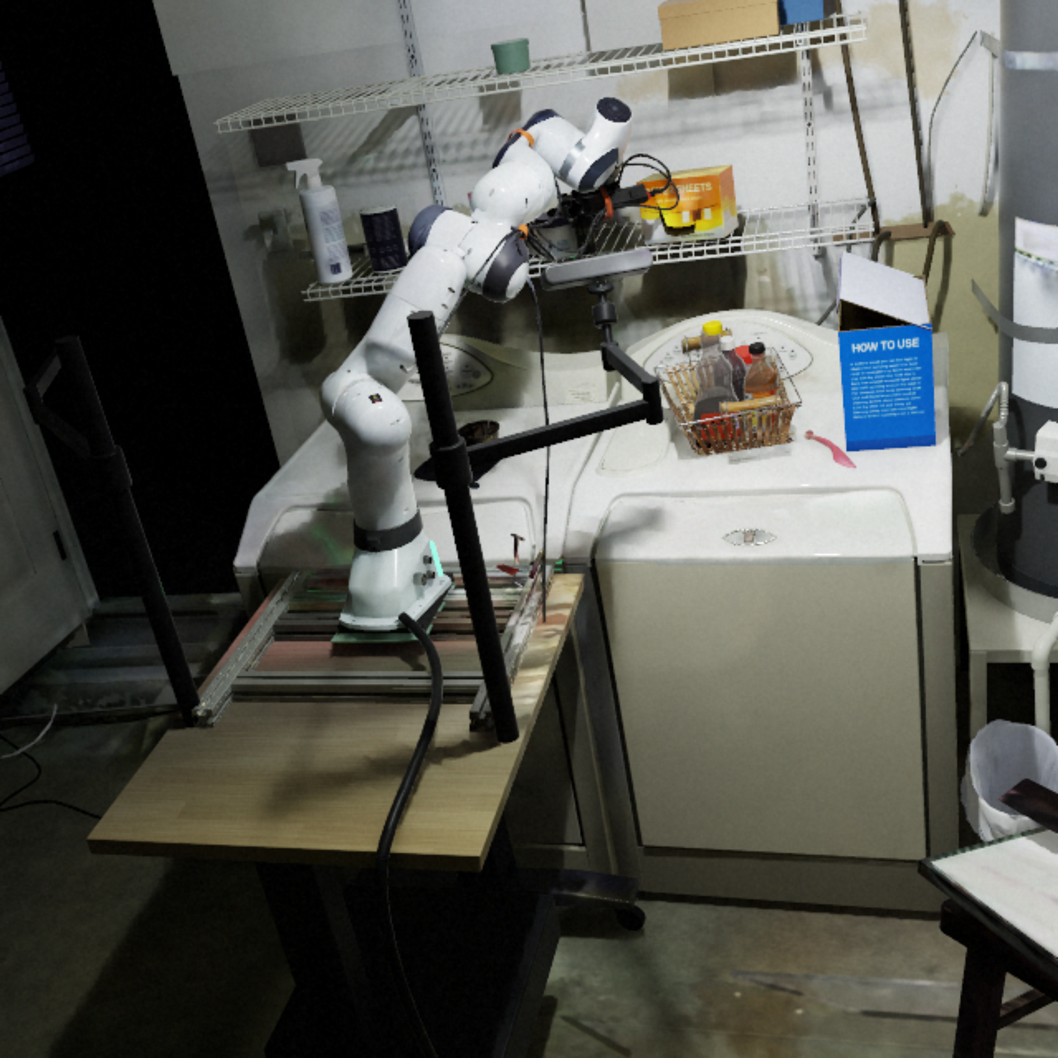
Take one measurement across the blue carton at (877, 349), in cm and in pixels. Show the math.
Actual size ≈ 15.9 cm
Endpoints: (840, 352), (932, 347)
Apparent size = √((932 − 840)² + (352 − 347)²) = 92 px
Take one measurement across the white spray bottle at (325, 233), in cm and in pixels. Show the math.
Actual size ≈ 21.0 cm
Endpoints: (315, 188), (337, 284)
Apparent size = √((337 − 315)² + (284 − 188)²) = 98 px
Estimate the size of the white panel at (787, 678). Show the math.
Actual size ≈ 55.6 cm
Endpoints: (616, 685), (918, 673)
Apparent size = √((918 − 616)² + (685 − 673)²) = 302 px
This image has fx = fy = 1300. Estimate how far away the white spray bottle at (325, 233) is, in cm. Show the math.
Depth = focal length × actual size ÷ apparent size = 1300 × 21.0 ÷ 98 = 278.6 cm
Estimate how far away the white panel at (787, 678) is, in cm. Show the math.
Depth = focal length × actual size ÷ apparent size = 1300 × 55.6 ÷ 302 = 239.3 cm
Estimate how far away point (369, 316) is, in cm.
325.2
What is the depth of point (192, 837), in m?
1.853
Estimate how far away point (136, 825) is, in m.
1.898
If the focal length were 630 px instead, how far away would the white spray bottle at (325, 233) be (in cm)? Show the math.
Depth = focal length × actual size ÷ apparent size = 630 × 21.0 ÷ 98 = 135.0 cm
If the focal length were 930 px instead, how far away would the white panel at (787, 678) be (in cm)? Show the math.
Depth = focal length × actual size ÷ apparent size = 930 × 55.6 ÷ 302 = 171.2 cm
